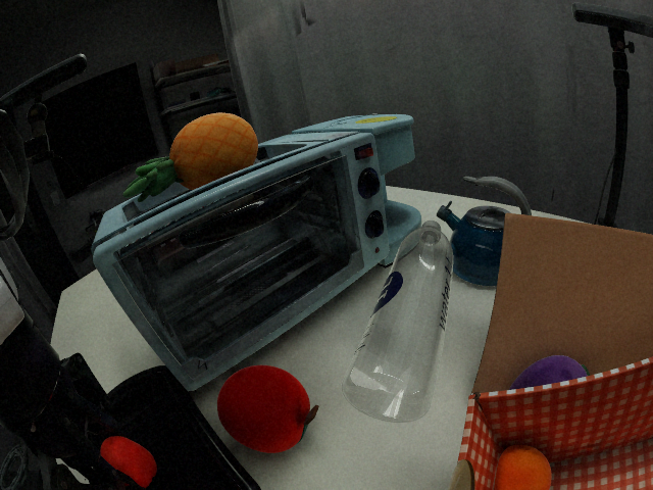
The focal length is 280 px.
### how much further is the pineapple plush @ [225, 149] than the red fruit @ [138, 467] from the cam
~10.6cm

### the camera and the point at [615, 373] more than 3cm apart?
yep

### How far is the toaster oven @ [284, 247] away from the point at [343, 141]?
~13.0cm

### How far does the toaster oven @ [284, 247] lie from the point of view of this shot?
~27.0cm

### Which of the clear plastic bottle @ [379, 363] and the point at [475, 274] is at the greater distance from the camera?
the point at [475, 274]

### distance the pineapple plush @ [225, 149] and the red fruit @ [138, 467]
~30.2cm

